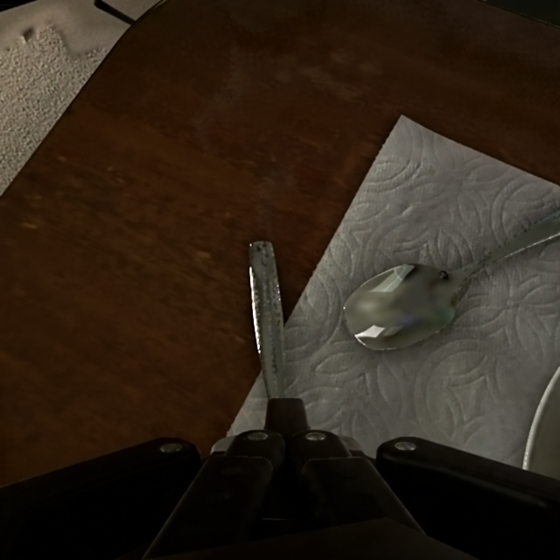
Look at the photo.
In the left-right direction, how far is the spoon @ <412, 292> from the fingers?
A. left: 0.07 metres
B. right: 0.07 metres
B. right: 0.07 metres
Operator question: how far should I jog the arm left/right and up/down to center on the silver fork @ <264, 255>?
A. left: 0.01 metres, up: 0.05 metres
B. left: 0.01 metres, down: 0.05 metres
A. left: 0.01 metres, up: 0.05 metres
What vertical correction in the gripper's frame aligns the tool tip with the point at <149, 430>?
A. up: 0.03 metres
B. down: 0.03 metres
B. down: 0.03 metres
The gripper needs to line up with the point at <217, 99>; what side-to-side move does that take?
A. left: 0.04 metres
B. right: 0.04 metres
A. left: 0.04 metres
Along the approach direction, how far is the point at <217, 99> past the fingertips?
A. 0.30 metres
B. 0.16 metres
B. 0.16 metres
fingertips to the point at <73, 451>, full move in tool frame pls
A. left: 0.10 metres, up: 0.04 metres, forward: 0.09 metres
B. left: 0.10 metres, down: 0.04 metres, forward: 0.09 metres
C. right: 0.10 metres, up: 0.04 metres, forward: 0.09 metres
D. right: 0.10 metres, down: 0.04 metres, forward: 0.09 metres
B. left: 0.10 metres, down: 0.04 metres, forward: 0.09 metres
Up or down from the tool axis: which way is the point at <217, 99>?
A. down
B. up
B. up
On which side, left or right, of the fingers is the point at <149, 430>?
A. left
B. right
A. left
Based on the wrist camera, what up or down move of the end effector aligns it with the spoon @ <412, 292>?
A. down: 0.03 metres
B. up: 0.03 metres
B. up: 0.03 metres
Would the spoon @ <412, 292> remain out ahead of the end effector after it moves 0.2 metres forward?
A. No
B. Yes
A. No
